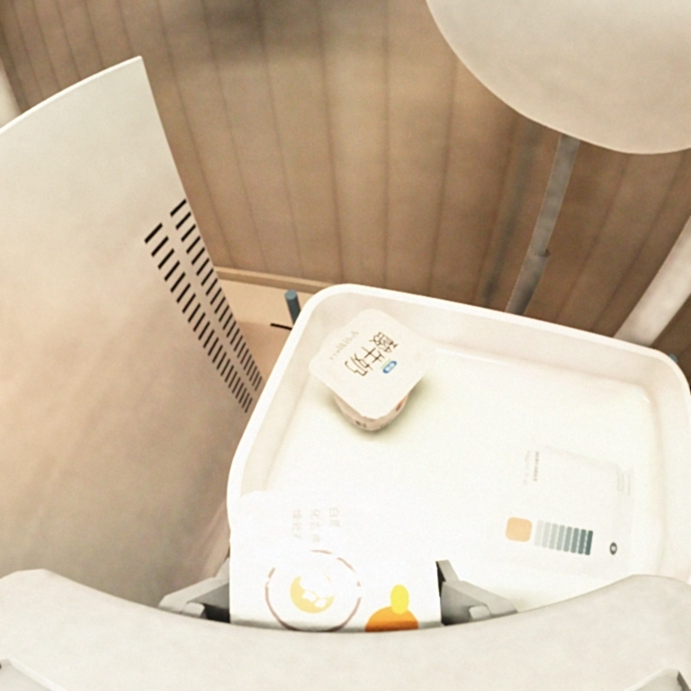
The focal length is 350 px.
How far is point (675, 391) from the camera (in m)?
0.210
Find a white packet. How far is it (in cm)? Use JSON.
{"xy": [556, 523], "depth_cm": 19.6}
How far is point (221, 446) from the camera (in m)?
0.332
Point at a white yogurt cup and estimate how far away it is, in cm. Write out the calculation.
Location: (379, 374)
Endpoints: (337, 403), (410, 330)
Span in the image = sqrt((410 - 337)**2 + (403 - 330)**2) = 103 px
True span ~ 6.9 cm
Depth = focal length * true span / span in the image = 350 * 6.9 / 103 = 23.4 cm
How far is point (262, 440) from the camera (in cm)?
22.2
